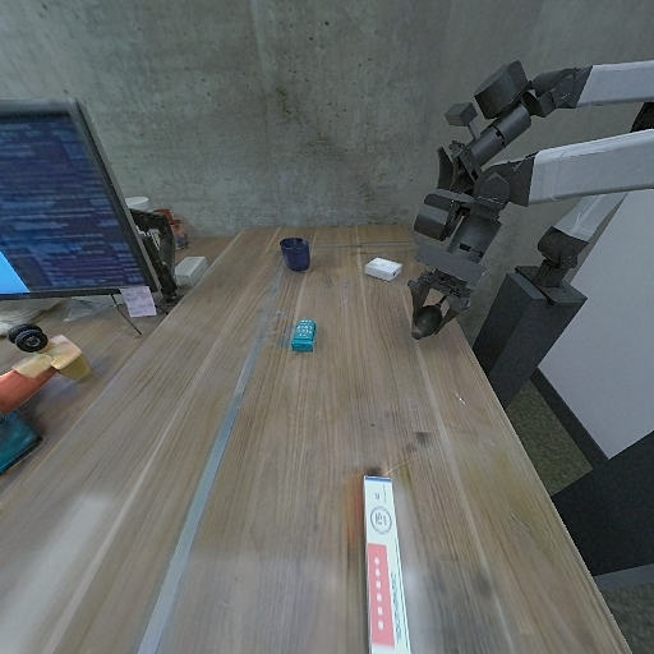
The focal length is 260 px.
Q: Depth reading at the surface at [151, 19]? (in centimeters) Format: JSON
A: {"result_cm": 79.7}
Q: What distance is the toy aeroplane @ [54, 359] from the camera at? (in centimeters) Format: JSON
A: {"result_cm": 50.5}
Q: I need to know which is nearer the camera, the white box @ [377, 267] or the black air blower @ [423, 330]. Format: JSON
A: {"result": "black air blower"}
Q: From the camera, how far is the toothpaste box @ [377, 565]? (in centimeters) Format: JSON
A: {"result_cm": 27.2}
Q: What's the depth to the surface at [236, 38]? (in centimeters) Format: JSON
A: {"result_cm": 81.3}
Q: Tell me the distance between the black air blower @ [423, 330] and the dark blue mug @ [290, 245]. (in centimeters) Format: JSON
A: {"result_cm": 56.0}
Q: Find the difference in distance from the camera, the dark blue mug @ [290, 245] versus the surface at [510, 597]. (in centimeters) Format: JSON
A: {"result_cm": 58.6}
